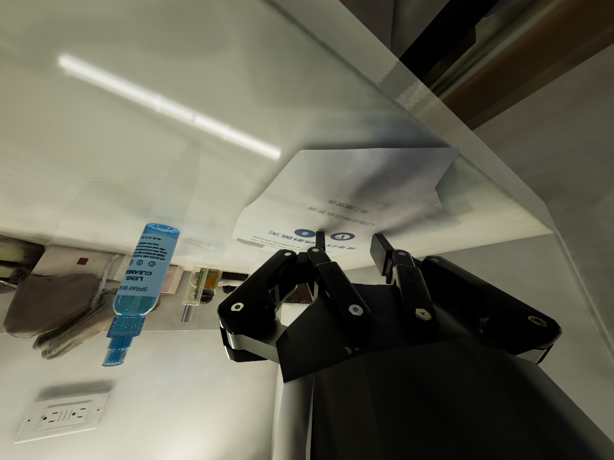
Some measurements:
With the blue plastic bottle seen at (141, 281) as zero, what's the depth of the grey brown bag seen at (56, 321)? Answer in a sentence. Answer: The grey brown bag seen at (56, 321) is farther by 10.7cm.
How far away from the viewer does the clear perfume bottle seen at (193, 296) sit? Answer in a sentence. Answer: I'd estimate 41.2cm.
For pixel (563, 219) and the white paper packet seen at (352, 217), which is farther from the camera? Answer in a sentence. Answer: Pixel (563, 219) is further.
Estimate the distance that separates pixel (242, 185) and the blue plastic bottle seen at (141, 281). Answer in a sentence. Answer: I'd say 14.3cm.
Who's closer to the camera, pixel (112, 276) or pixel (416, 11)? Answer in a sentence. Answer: It's pixel (416, 11).
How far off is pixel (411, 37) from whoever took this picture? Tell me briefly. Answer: Maybe 15.2cm.
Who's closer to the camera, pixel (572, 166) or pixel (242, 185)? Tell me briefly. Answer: Pixel (242, 185).
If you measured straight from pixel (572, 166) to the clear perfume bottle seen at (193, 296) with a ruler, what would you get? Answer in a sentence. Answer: The distance is about 58.9cm.
